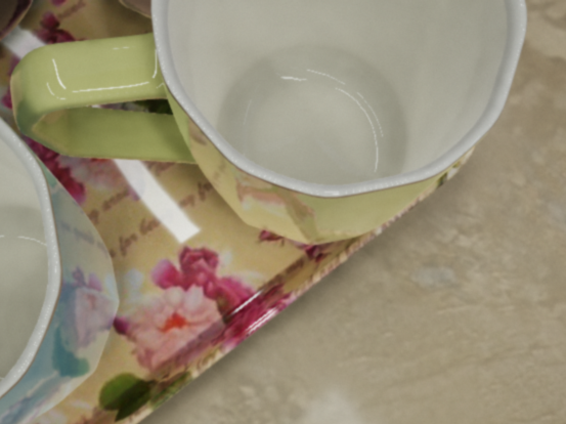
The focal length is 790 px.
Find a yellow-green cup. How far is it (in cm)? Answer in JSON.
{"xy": [276, 91], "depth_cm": 27.8}
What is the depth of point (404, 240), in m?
0.285
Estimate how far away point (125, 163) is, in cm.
28.0
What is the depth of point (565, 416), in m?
0.279
